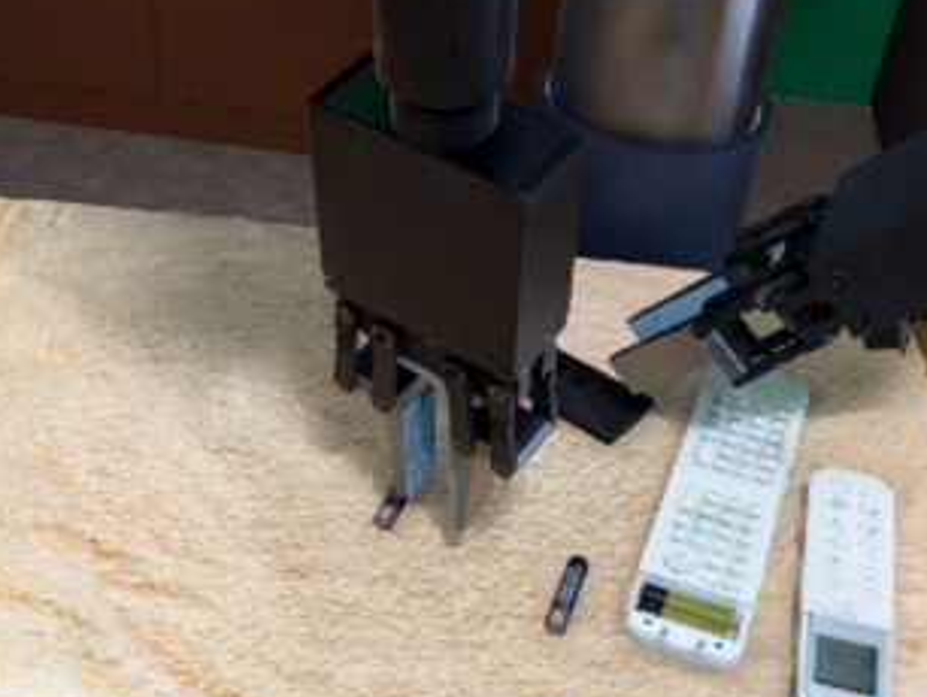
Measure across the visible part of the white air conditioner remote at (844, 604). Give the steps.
True size ~ 4.3 cm
Edges: (800, 604), (892, 604)
Size in pixels = 892 - 800 = 92 px
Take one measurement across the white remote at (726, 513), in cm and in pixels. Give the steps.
True size ~ 5.5 cm
Edges: (663, 497), (775, 527)
Size in pixels = sqrt((775 - 663)**2 + (527 - 497)**2) = 116 px
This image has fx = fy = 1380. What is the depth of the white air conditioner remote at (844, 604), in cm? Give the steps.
Distance = focal length * true size / size in pixels = 1380 * 4.3 / 92 = 64.5 cm
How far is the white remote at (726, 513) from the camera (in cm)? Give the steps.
Distance = focal length * true size / size in pixels = 1380 * 5.5 / 116 = 65.4 cm
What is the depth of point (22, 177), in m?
2.339
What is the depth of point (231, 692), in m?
0.594
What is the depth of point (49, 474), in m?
0.689
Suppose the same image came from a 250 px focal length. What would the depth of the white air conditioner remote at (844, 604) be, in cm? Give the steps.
Distance = focal length * true size / size in pixels = 250 * 4.3 / 92 = 11.7 cm
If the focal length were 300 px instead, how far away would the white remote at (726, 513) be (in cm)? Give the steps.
Distance = focal length * true size / size in pixels = 300 * 5.5 / 116 = 14.2 cm
